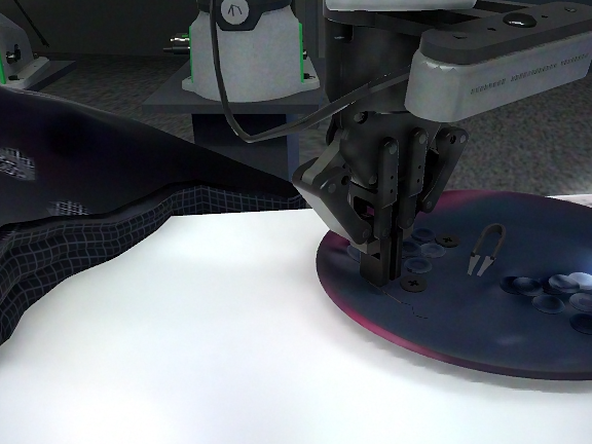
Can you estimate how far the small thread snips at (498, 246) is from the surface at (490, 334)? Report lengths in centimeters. 9.9 cm
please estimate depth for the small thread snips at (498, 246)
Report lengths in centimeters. 46.9 cm
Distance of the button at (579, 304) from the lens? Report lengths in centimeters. 41.1 cm
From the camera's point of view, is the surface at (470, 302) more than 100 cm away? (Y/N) N
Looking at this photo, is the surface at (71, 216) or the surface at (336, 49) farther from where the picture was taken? the surface at (71, 216)
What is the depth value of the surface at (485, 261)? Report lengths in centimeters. 45.6 cm
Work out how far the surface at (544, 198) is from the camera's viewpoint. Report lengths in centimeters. 52.5 cm
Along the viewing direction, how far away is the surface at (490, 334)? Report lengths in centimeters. 39.1 cm
